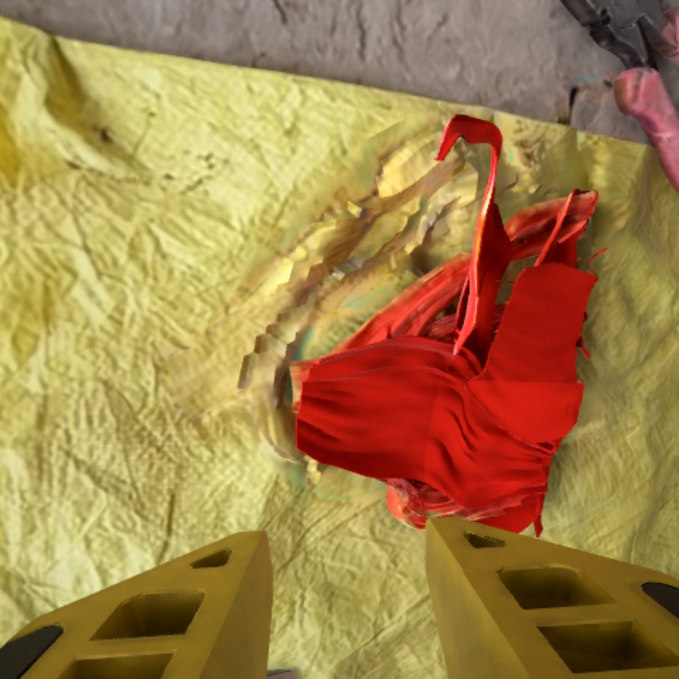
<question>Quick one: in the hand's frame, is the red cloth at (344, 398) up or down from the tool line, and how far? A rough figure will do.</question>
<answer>Down by 1 in.</answer>
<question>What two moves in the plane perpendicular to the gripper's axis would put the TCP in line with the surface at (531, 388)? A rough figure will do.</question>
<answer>Right by 3 in / down by 1 in.</answer>
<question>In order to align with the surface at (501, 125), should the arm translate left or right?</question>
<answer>Right.</answer>
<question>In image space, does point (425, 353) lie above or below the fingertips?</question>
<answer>Above.</answer>
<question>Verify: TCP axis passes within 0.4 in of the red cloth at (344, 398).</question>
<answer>Nope.</answer>
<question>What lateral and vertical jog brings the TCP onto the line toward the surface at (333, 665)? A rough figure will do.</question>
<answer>Left by 0 in / down by 6 in.</answer>
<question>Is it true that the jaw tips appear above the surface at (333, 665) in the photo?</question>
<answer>Yep.</answer>
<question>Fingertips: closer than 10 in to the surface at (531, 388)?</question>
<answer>Yep.</answer>
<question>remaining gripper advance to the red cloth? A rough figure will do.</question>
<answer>4 in.</answer>
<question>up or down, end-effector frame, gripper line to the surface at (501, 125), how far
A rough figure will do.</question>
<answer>Up by 3 in.</answer>
